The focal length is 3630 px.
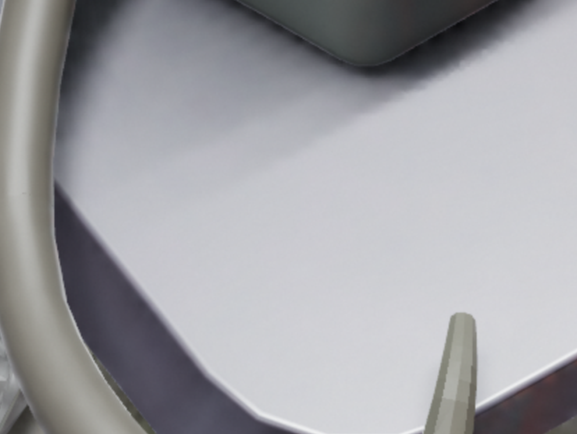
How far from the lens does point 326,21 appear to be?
1.347 feet

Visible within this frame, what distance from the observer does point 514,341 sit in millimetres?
393

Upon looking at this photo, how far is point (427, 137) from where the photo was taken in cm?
41.0

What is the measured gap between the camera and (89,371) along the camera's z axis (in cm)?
37.8

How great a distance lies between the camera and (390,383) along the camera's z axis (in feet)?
1.277

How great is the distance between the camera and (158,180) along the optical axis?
0.405 meters

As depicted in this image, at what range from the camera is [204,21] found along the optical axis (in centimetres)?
41.9

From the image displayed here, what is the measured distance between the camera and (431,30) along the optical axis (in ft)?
1.363

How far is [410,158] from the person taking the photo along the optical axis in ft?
1.339

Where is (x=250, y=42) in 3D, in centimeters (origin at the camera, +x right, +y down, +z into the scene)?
(-0.4, -2.0, 41.7)

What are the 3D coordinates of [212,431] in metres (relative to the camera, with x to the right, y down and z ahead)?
(-0.008, 0.023, 0.395)
